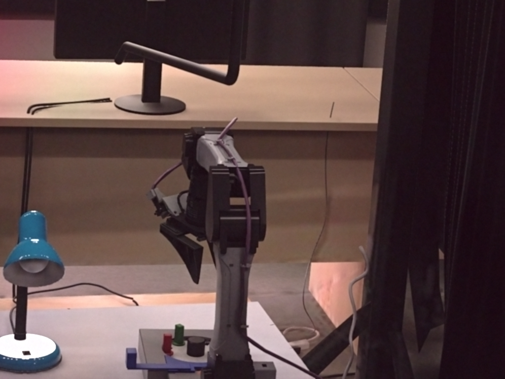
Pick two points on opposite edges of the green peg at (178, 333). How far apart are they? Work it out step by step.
Physical size ≈ 4.2 cm
Edges: (178, 323), (178, 346)
Size in pixels = 346 − 323 = 23 px
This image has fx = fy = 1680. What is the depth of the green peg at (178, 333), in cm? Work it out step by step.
Distance from the camera = focal length × physical size ÷ size in pixels = 1680 × 4.2 ÷ 23 = 306.8 cm
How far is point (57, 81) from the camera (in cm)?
486.3
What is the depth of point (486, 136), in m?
3.98
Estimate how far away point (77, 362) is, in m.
3.13
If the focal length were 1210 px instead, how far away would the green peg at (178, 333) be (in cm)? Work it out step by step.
Distance from the camera = focal length × physical size ÷ size in pixels = 1210 × 4.2 ÷ 23 = 221.0 cm
